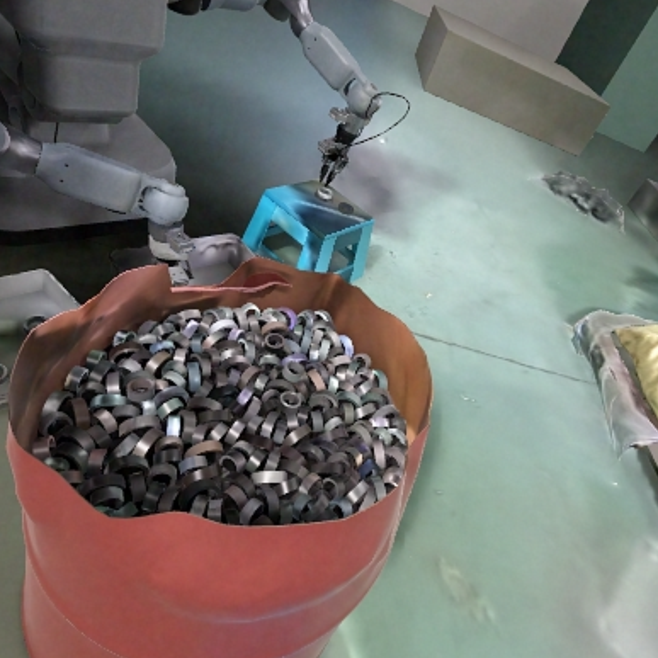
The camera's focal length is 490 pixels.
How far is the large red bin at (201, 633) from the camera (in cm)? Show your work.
Physical size: about 41.9 cm
Edges: (15, 491), (411, 491)
Size in the image = 411 - 15 = 396 px
Distance from the camera = focal length * physical size / size in the image = 490 * 41.9 / 396 = 51.8 cm
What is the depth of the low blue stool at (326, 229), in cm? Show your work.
Physical size: about 39.6 cm
Edges: (256, 206), (368, 244)
Size in the image = sqrt((368 - 256)^2 + (244 - 206)^2) = 118 px
Distance from the camera = focal length * physical size / size in the image = 490 * 39.6 / 118 = 164.4 cm
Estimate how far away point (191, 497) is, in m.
0.64
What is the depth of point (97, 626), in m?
0.56
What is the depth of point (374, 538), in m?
0.58
